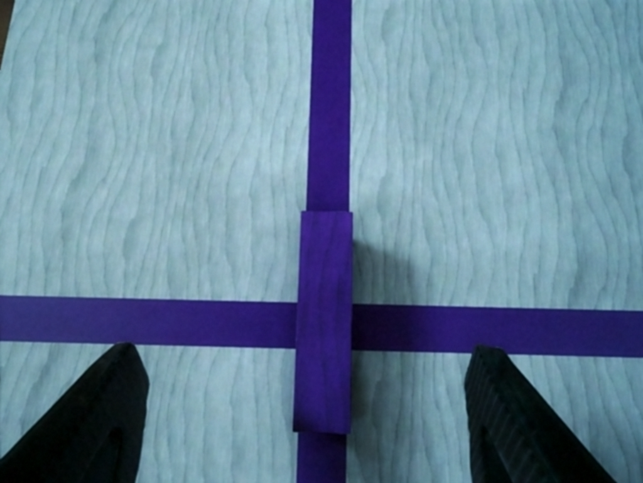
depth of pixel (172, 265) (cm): 16.0
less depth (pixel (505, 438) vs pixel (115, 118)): pixel (505, 438)
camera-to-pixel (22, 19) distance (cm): 18.4
